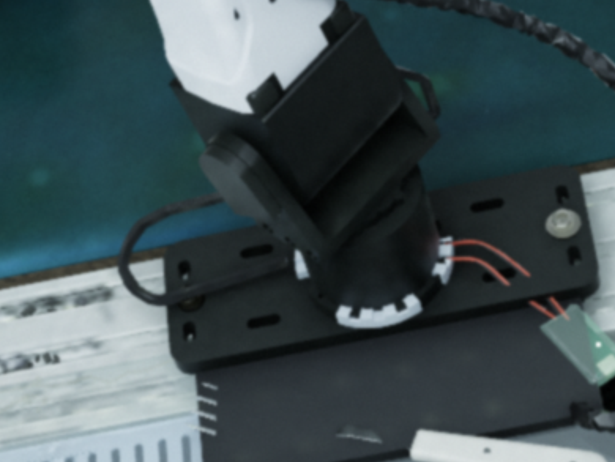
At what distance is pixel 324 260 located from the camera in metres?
1.055

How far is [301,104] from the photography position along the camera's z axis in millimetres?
1015

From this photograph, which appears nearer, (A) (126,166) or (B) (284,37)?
(B) (284,37)

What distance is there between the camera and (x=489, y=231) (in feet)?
3.699

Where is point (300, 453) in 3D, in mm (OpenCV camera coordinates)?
(-3, 99, 1090)

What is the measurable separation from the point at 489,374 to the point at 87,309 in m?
0.205

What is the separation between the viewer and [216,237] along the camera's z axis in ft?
3.798

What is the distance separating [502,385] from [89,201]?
0.800 ft

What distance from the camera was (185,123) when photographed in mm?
1226

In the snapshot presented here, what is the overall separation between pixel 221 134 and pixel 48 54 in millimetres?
258

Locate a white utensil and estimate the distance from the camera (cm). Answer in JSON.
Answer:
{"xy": [505, 459], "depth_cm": 106.5}

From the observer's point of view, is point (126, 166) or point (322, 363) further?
point (126, 166)

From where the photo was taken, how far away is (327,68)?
101.9cm

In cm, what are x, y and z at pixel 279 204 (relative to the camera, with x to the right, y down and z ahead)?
(-1.2, -1.1, 103.7)

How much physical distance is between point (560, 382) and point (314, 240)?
0.131m

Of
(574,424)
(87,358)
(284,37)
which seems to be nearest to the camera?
(284,37)

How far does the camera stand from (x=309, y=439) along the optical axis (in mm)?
1093

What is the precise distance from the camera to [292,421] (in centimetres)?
110.0
